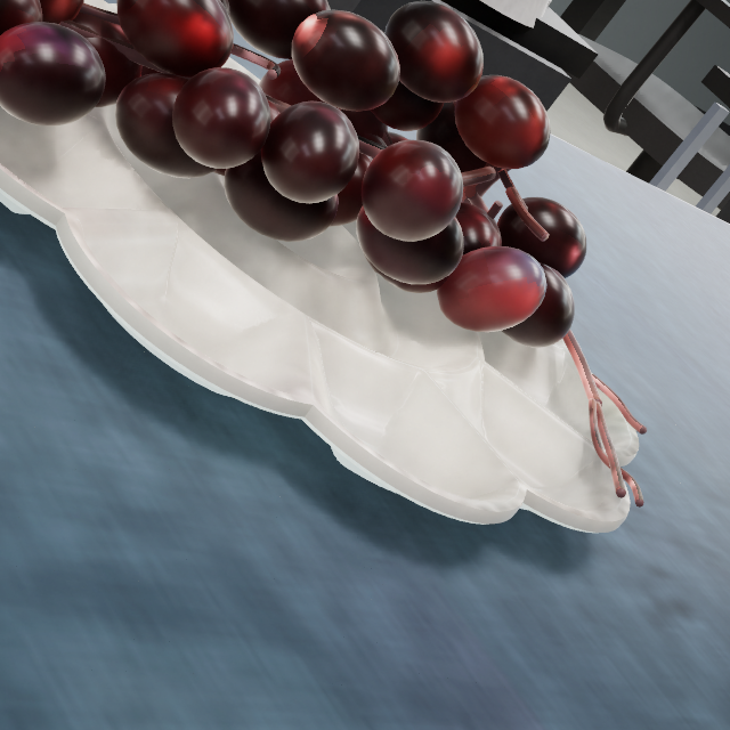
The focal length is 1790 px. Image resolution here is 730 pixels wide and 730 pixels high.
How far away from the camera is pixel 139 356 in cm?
29.6

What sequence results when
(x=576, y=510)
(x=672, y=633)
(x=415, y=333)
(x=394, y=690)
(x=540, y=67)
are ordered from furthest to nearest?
(x=540, y=67), (x=415, y=333), (x=672, y=633), (x=576, y=510), (x=394, y=690)

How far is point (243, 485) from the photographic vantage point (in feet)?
0.923

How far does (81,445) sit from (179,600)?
0.031 meters

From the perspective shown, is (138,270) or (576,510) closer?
(138,270)

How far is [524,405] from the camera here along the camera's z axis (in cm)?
35.9

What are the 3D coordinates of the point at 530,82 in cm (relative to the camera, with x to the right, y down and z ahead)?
(8.0, -13.6, 86.1)

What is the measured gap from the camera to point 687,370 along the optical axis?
52.8 centimetres

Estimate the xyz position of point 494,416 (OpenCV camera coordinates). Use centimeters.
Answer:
(2.6, 1.0, 35.6)

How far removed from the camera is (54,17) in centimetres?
31.5

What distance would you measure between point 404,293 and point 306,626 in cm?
14.1

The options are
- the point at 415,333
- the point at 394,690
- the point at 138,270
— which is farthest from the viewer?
the point at 415,333

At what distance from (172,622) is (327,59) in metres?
0.132

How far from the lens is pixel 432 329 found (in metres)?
0.376

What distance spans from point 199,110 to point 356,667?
4.07 inches

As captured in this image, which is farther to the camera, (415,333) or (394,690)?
(415,333)

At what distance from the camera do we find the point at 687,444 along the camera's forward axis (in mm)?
463

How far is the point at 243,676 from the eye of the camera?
23.5 centimetres

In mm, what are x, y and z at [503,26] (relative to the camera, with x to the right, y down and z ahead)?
(65, -159, 842)

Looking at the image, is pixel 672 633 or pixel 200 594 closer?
pixel 200 594

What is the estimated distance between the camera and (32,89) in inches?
11.69

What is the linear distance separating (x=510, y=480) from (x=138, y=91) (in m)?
0.095

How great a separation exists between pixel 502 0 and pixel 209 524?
593 millimetres
